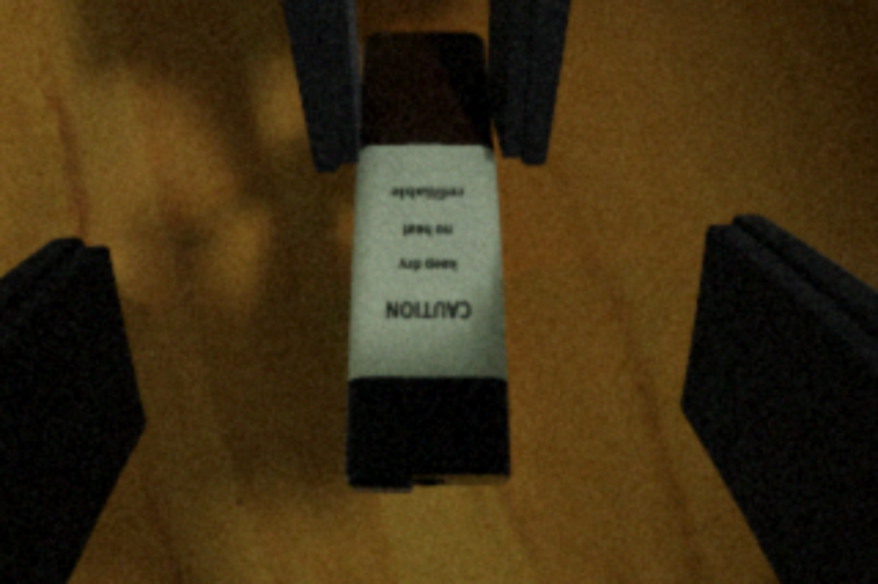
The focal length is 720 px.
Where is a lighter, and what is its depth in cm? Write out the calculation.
Pixel: (429, 141)
Edge pixels: (351, 261), (501, 261)
Apparent size = 501 - 351 = 150 px
Physical size ≈ 2.3 cm
Distance from the camera = focal length · physical size / apparent size = 720 · 2.3 / 150 = 11.0 cm
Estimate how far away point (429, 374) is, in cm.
10.4
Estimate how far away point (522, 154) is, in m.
0.112
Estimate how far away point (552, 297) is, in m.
0.237
